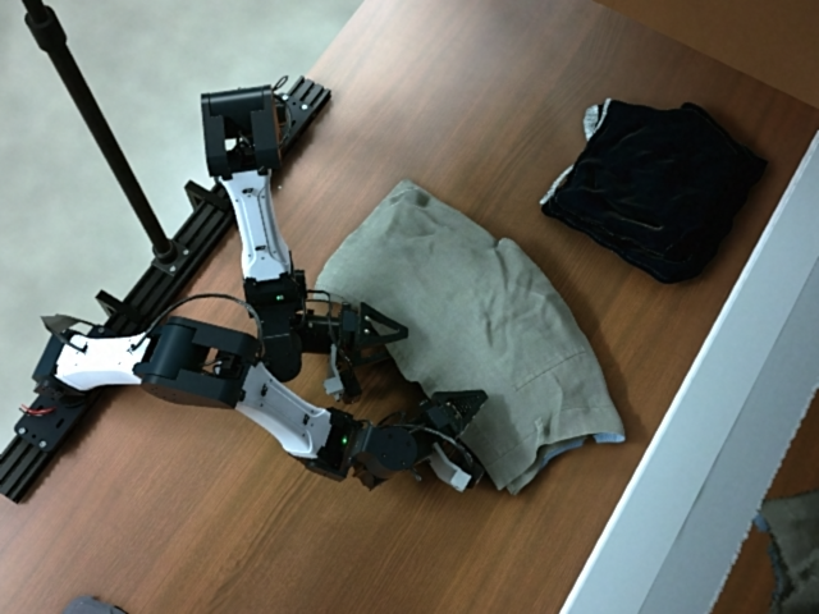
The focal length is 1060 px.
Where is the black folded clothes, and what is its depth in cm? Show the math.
Position in the image: (623, 192)
Edge pixels: (587, 139), (733, 225)
Size in the image = √((733 - 587)² + (225 - 139)²) = 169 px
Physical size ≈ 26.5 cm
Distance = focal length × physical size / size in the image = 1060 × 26.5 / 169 = 166.2 cm
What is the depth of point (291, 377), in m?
1.446
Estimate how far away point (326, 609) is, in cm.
144.9
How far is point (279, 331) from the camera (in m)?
1.428
